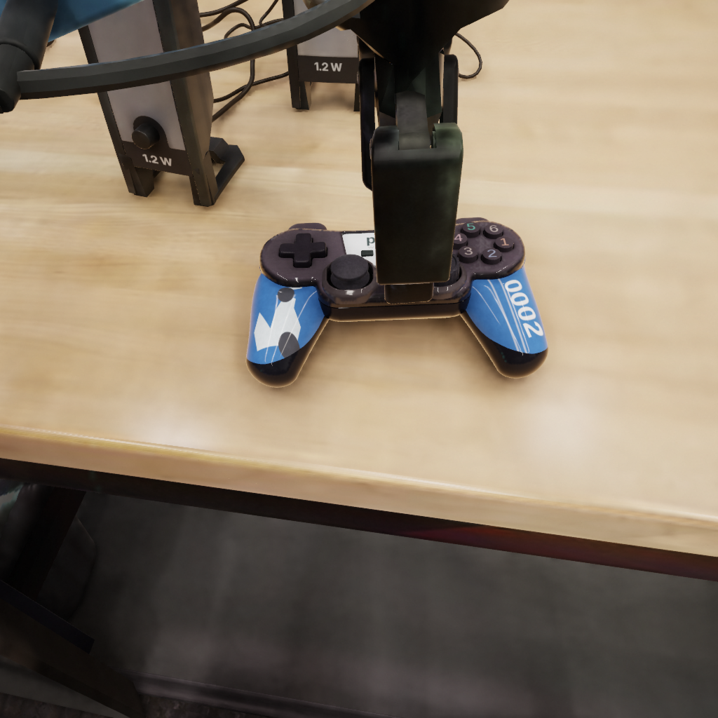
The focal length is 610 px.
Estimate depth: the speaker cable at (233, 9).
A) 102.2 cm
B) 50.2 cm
B) 50.2 cm
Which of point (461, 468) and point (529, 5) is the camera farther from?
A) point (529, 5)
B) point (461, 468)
A) point (529, 5)
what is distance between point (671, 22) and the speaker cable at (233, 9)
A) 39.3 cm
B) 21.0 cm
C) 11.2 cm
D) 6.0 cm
A) 39.3 cm
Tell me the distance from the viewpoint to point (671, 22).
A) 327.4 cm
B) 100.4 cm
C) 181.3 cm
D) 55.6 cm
D) 55.6 cm
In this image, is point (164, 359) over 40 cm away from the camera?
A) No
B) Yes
A) No
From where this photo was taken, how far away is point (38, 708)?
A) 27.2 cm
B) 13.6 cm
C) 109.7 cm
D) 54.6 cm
C) 109.7 cm
